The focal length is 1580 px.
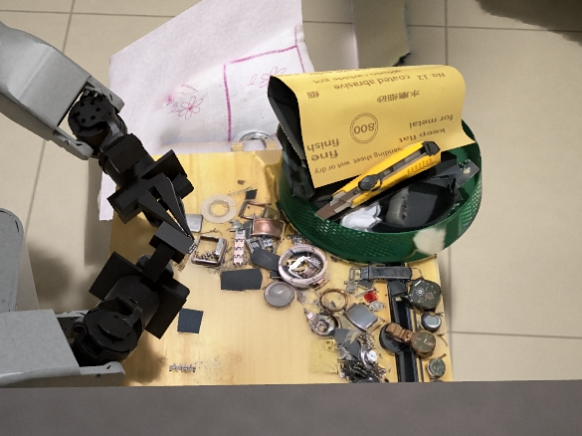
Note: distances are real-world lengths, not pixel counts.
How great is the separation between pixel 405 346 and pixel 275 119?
55.7 centimetres

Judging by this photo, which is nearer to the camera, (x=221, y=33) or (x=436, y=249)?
(x=436, y=249)

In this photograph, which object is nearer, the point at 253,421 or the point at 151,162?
the point at 253,421

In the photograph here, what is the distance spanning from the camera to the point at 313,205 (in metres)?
2.058

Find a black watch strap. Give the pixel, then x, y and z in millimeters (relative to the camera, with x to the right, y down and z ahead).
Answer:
(381, 272), at (117, 70, 2031)

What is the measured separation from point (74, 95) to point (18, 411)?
770 mm

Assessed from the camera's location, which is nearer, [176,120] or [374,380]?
[374,380]

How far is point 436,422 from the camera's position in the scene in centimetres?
130.2

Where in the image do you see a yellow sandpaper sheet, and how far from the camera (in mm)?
[321,130], 2065 mm

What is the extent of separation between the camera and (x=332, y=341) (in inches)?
77.30

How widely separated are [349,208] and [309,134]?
110mm

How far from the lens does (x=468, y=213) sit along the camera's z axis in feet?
6.773

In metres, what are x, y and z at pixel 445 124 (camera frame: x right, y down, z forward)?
(0.204, -0.123, 2.096)

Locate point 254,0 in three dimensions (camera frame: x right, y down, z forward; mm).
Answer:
(-58, -343, 2488)

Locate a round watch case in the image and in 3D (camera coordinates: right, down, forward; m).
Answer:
[320,281], at (0.038, 0.081, 2.021)

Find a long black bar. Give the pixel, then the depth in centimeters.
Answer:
(388, 341), 196.3 centimeters

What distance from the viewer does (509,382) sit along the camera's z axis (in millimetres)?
1329

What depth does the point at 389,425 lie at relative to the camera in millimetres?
1300

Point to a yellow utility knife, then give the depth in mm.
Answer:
[383, 174], 2048 mm

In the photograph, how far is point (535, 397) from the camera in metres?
1.319

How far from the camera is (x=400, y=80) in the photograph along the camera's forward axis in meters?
2.079

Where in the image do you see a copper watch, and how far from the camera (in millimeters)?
(420, 346), 1951 millimeters

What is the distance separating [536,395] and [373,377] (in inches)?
23.91
